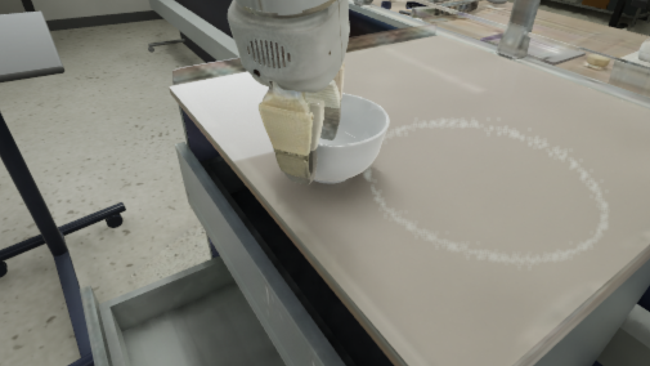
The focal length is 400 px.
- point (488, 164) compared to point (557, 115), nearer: point (488, 164)
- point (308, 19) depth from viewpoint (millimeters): 269
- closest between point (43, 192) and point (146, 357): point (146, 357)
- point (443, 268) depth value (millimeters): 353
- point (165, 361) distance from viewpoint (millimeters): 762
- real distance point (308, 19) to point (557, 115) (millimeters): 503
